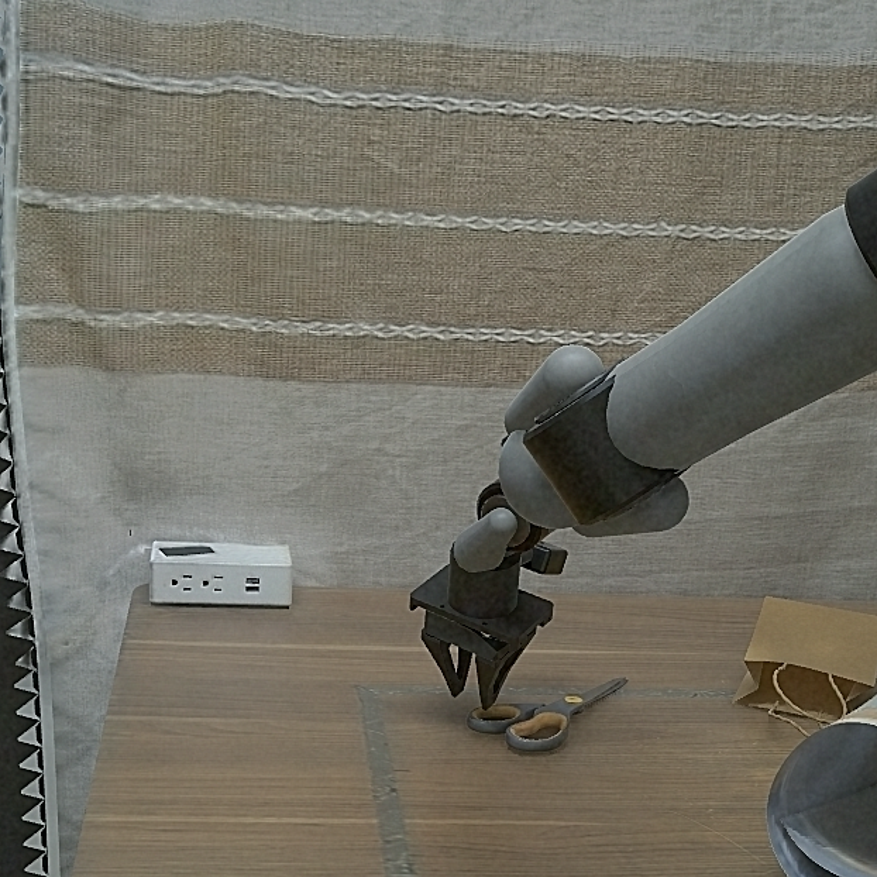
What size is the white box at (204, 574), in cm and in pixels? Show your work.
Actual size: about 13.9 cm
Endpoints: (149, 573), (292, 576)
Size in pixels = sqrt((292 - 149)^2 + (576 - 573)^2) = 143 px
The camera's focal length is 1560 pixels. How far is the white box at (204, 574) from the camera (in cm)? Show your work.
Depth = focal length * actual size / size in pixels = 1560 * 13.9 / 143 = 151.6 cm
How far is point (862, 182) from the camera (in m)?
0.73
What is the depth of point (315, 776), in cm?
120.1
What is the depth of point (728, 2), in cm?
149.0
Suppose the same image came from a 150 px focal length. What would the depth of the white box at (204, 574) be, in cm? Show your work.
Depth = focal length * actual size / size in pixels = 150 * 13.9 / 143 = 14.6 cm
